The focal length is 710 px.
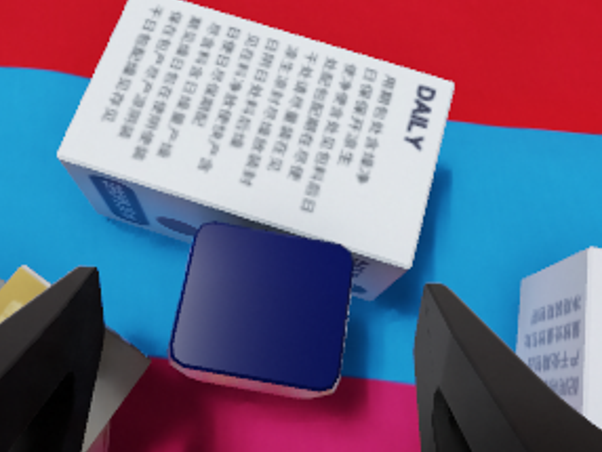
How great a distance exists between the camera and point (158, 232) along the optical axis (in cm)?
16.7

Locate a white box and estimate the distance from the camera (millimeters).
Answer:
[354, 141], 135 millimeters

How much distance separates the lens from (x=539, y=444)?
6.8 cm

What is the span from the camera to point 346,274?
0.119m

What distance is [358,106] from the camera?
0.448 feet

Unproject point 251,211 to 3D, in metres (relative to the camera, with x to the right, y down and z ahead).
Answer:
(-0.009, -0.003, 0.130)

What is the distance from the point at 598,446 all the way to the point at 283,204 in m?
0.073

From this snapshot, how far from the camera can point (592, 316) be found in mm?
135

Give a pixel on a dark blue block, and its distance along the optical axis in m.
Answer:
[232,333], 0.116 m

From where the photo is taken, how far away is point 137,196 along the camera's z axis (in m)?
0.140

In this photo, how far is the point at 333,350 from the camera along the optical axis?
11.6 centimetres

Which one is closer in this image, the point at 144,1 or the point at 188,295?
the point at 188,295

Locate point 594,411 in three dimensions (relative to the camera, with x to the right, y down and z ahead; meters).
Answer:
(0.051, 0.031, 0.131)

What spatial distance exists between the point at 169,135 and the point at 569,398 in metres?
0.088

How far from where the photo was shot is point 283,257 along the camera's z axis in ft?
0.391

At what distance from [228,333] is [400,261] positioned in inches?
1.35

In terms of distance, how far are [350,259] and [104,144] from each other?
5.0cm
